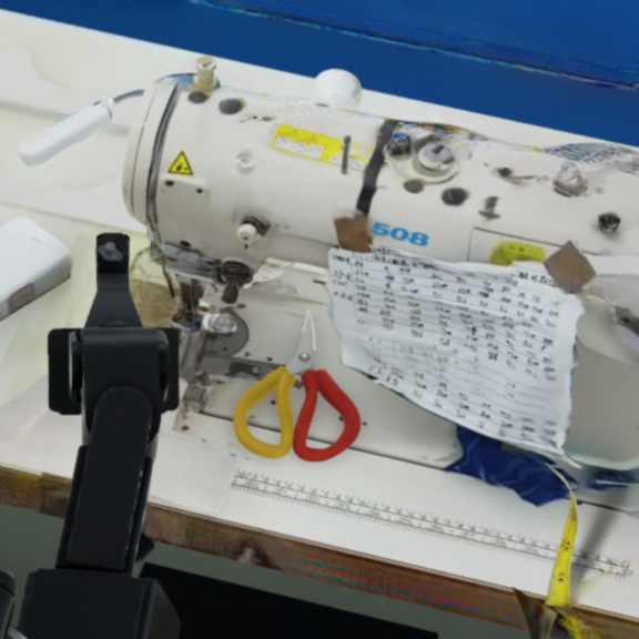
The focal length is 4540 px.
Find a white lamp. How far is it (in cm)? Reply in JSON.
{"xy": [37, 158], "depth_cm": 370.3}
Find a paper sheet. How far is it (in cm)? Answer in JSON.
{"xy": [496, 371], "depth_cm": 356.8}
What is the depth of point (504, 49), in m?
4.338
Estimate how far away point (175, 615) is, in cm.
338.4
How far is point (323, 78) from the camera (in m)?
3.661
